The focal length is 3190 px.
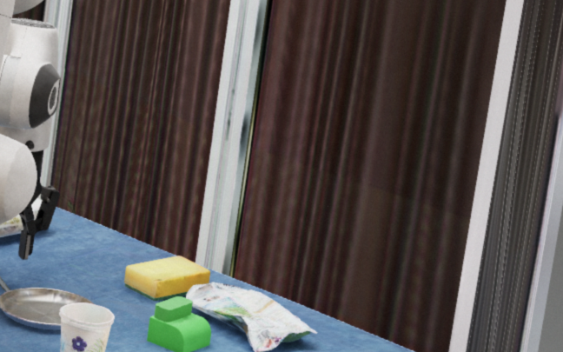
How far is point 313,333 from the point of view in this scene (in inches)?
176.39

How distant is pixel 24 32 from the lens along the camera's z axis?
14.230ft

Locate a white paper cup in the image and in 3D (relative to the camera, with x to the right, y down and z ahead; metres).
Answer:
(82, 342), at (-0.261, 0.218, 4.174)

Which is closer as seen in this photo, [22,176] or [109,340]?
[22,176]

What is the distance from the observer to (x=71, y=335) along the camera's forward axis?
4.177m

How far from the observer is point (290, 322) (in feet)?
14.538

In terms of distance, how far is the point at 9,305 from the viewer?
173.81 inches

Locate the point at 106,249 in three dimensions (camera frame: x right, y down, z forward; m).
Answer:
(-0.258, 0.107, 4.694)

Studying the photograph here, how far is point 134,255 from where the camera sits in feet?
15.374

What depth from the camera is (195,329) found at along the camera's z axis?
4.350 meters

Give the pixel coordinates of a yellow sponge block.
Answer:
[161,276]

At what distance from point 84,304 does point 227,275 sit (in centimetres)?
46.5

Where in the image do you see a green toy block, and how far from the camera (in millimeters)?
(170, 322), 4347 millimeters

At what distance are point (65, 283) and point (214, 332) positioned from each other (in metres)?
0.245

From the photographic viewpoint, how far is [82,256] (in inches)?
183.02

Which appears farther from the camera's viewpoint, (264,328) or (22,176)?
(264,328)

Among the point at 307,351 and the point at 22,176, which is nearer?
the point at 22,176

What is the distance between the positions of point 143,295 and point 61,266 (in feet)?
0.477

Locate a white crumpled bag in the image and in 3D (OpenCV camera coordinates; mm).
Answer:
(250, 304), at (-43, 181, 4482)

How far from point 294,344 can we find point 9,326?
39.8 centimetres

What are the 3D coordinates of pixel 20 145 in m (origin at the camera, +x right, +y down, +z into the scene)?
(-0.316, -0.037, 3.856)
